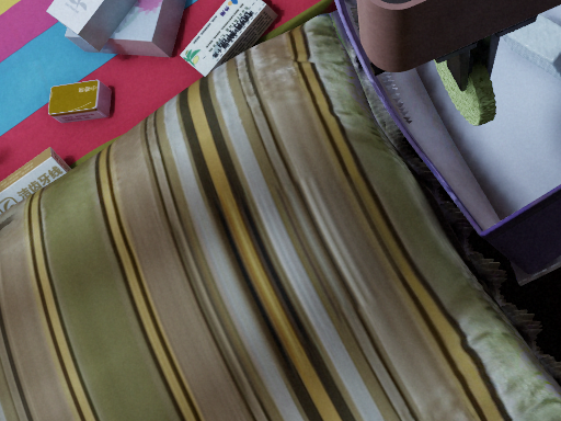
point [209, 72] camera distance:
1.216 m
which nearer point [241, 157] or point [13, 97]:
Point [241, 157]
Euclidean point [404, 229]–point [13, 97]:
0.413 m
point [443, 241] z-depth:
1.073 m
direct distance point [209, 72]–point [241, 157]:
0.121 m
